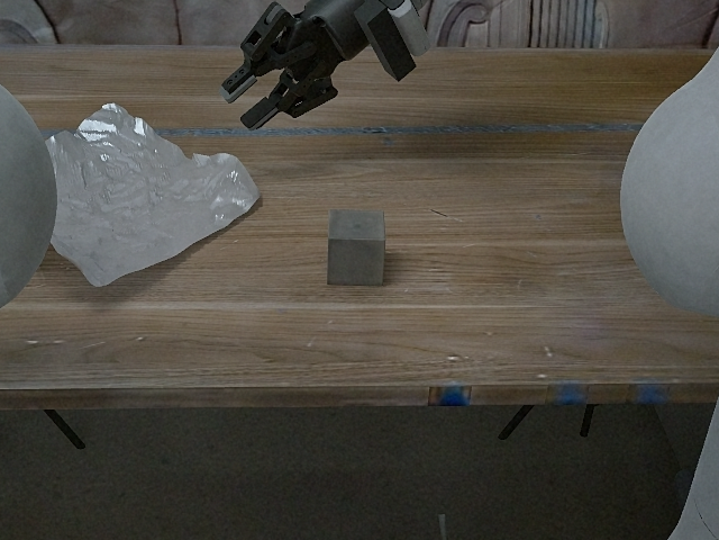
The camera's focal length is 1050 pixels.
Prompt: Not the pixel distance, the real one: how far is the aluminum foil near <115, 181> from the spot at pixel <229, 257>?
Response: It's about 7.1 inches.

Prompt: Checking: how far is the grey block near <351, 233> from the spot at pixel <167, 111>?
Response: About 16.6 inches, straight-line.

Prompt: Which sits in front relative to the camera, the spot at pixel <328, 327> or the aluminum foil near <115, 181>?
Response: The spot at pixel <328, 327> is nearer.

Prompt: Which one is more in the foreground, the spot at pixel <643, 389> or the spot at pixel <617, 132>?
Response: The closer one is the spot at pixel <643, 389>.

